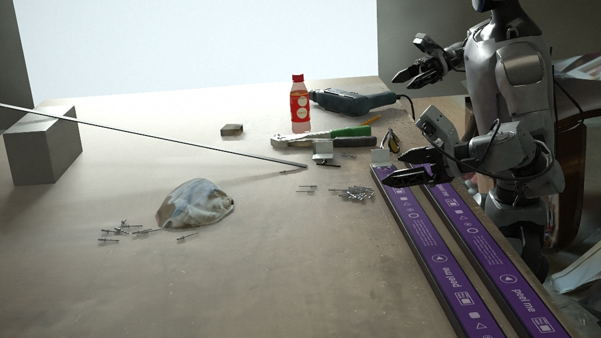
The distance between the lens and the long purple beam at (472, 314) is 3 feet.
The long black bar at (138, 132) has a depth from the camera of 5 feet.
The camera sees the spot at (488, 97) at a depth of 4 feet.
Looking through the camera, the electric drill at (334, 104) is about 7 feet away.
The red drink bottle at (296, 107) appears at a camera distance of 6 feet.
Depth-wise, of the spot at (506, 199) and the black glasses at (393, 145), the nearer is the spot at (506, 199).
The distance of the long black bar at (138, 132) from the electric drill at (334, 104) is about 2 feet.
